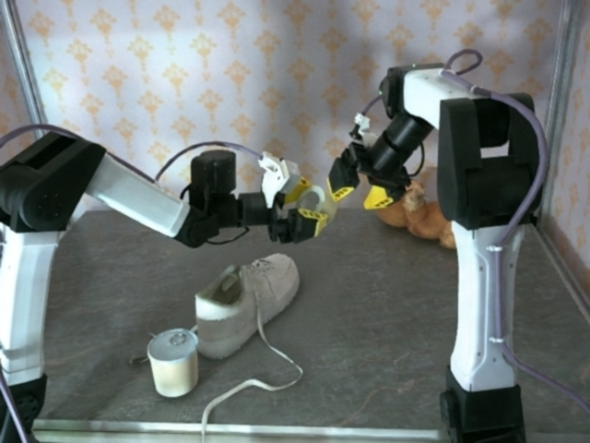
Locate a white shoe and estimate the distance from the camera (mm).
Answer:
[219,305], 908 mm

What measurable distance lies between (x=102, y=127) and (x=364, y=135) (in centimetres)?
75.4

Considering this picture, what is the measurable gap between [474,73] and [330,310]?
631 mm

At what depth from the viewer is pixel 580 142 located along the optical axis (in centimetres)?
117.8

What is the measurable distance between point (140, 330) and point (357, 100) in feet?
2.286

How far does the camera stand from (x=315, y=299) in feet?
3.539

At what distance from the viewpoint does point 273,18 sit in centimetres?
123.5

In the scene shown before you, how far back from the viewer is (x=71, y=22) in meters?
1.273

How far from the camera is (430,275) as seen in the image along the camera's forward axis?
3.707 ft

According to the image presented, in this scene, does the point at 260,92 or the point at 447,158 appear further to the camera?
the point at 260,92

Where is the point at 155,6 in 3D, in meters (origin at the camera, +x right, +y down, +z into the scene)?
(-0.307, -0.471, 1.243)

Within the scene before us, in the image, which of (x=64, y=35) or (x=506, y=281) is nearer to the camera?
(x=506, y=281)

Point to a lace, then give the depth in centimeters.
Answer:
[249,382], 88.7 centimeters

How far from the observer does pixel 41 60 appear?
1319mm

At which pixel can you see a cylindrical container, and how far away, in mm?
[167,356], 838 mm

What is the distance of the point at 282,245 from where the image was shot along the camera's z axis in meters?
1.265

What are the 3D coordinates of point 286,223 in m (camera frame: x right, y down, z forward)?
(-0.014, 0.004, 0.921)

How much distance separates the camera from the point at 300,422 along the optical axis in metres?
0.816

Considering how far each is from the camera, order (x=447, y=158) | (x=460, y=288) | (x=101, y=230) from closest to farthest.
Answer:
(x=447, y=158) < (x=460, y=288) < (x=101, y=230)

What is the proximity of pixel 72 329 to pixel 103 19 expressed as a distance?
0.686 meters
